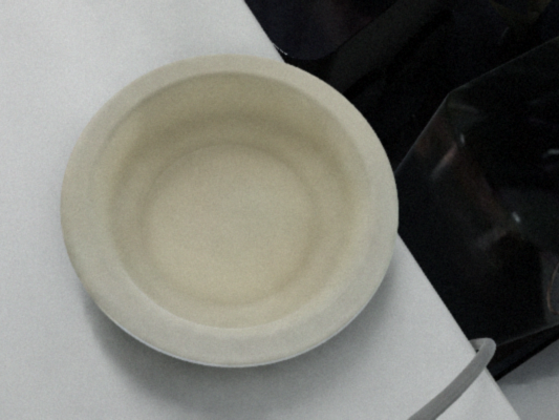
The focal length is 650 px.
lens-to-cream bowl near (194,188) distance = 0.346 m.
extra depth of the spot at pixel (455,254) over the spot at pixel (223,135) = 0.491 m.
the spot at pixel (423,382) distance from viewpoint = 0.325 m.
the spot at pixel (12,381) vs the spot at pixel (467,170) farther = The spot at pixel (467,170).
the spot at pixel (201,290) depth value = 0.328 m.
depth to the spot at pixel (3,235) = 0.327 m.
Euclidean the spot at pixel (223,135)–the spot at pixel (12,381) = 0.163 m.
